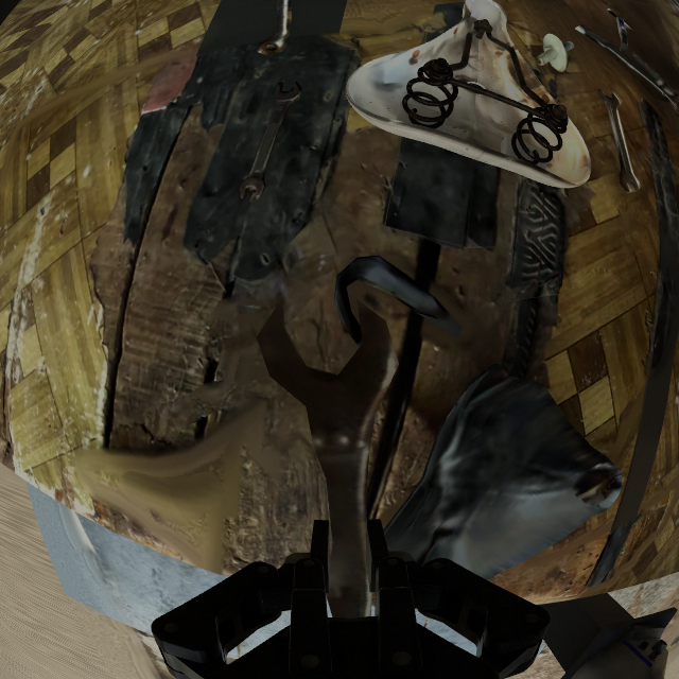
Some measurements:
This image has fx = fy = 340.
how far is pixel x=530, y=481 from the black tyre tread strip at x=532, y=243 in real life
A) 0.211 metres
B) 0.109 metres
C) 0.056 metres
A

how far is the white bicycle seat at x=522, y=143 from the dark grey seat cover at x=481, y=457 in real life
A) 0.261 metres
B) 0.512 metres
A

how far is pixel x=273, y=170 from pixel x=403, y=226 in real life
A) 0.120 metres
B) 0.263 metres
A

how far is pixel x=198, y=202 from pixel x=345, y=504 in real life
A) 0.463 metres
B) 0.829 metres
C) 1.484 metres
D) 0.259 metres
D

